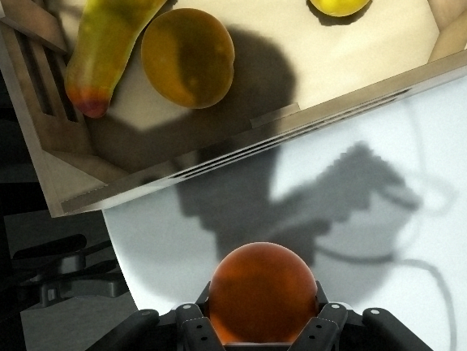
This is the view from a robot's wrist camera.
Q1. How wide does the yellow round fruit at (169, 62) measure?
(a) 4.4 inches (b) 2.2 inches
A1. (b)

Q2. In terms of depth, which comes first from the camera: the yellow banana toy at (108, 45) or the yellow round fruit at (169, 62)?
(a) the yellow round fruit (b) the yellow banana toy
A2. (a)

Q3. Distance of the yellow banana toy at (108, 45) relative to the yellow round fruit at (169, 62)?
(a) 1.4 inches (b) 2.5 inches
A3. (b)

